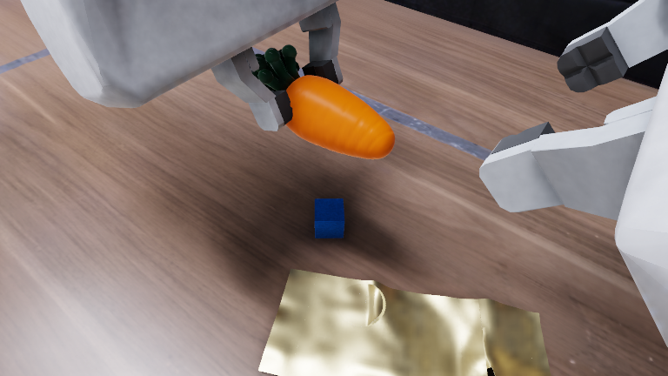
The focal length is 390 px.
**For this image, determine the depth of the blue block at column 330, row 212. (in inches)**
12.8 inches

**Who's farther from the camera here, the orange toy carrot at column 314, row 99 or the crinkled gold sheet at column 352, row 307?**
the crinkled gold sheet

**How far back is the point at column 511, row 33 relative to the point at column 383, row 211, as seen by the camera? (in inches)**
9.9 inches

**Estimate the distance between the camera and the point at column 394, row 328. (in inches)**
11.0 inches

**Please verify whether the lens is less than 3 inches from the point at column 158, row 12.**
nope

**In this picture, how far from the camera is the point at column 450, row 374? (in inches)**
10.3 inches

